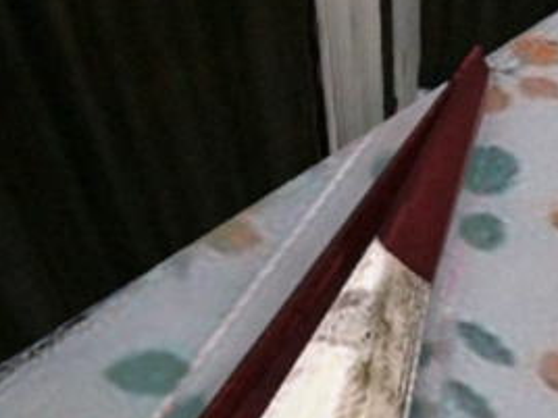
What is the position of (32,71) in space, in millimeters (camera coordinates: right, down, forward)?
(-168, -93, 638)

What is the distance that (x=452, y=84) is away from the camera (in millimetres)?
416

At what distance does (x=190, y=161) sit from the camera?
723 mm

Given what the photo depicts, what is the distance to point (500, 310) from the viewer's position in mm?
356

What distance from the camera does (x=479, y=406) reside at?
0.326 m

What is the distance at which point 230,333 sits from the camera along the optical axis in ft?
1.197

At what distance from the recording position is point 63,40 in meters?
0.628

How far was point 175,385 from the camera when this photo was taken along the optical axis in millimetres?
350

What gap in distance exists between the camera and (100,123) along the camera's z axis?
0.677 meters

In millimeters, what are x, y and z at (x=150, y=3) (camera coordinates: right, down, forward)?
(-85, -138, 624)

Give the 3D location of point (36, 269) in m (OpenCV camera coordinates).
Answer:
(-0.200, 0.052, 0.760)

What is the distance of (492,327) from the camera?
13.81 inches
